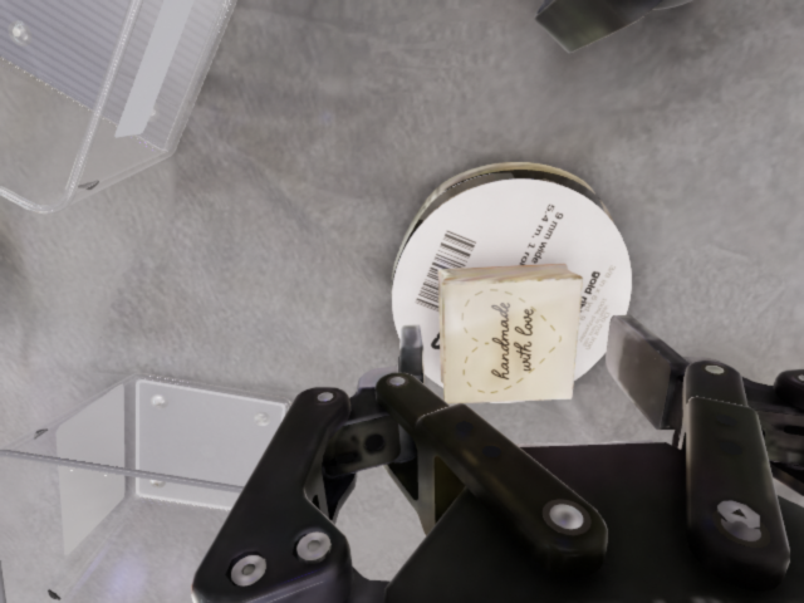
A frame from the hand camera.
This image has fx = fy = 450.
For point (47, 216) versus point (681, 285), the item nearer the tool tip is point (681, 285).
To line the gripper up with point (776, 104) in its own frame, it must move 8.3 cm up.
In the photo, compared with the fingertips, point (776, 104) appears higher.
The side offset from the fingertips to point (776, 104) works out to 11.0 cm to the right.
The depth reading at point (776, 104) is 18.1 cm.
